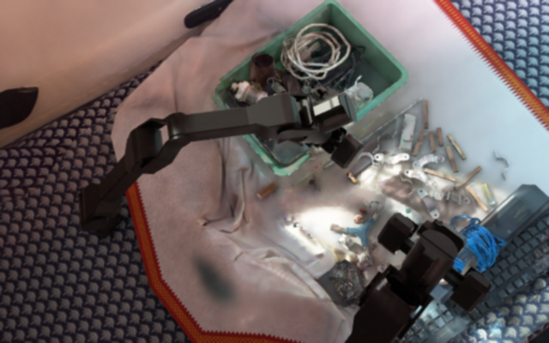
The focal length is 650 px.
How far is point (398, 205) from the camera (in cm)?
144.2
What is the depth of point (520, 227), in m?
1.319
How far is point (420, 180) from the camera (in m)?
1.453
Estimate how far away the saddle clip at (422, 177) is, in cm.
143.4
